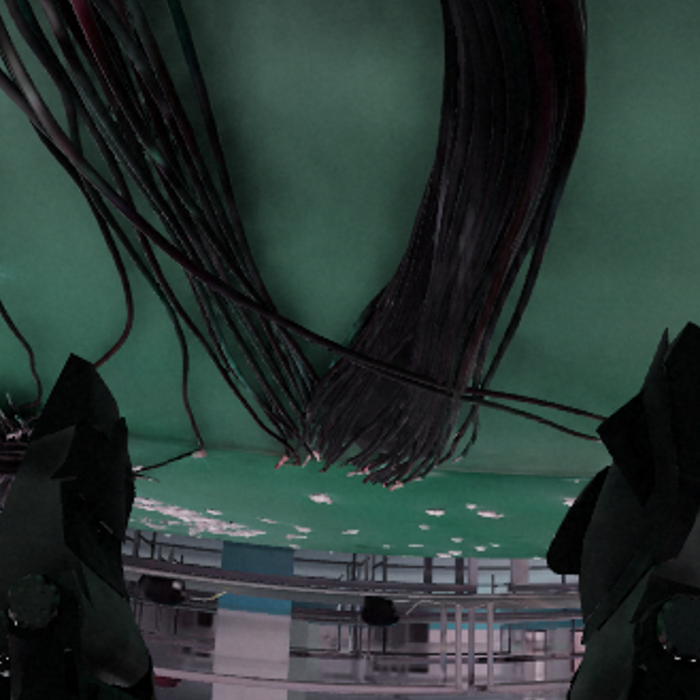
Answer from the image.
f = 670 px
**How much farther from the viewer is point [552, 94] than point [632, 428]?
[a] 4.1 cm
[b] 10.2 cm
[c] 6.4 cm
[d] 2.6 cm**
[d] 2.6 cm

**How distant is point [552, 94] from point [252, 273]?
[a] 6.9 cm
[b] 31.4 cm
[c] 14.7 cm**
[c] 14.7 cm

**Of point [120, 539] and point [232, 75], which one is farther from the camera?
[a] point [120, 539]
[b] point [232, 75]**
[b] point [232, 75]

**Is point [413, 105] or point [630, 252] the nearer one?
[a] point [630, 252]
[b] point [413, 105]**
[b] point [413, 105]

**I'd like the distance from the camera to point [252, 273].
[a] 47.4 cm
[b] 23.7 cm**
[b] 23.7 cm

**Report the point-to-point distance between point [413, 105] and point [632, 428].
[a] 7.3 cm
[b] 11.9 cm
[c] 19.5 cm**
[b] 11.9 cm

